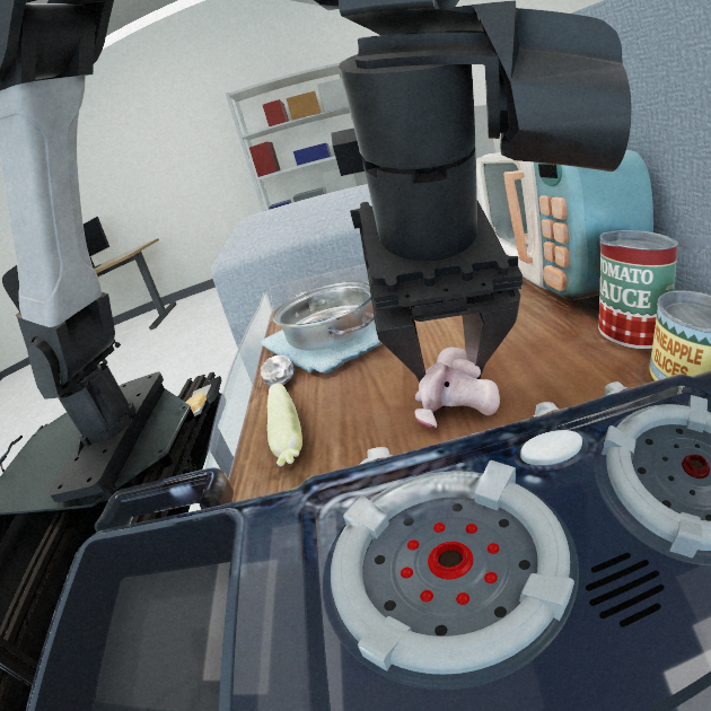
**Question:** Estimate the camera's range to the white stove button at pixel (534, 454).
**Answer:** 6.3 inches from the camera.

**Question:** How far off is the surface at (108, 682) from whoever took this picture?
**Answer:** 4.9 inches or so.

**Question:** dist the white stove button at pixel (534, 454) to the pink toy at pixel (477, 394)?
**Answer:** The distance is about 3.7 inches.

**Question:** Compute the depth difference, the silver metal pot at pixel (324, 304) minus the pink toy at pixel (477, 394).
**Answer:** Close to 7.6 inches.

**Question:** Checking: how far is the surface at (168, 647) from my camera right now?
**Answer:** 5.6 inches from the camera.

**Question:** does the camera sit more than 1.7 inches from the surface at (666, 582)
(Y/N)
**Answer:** Y

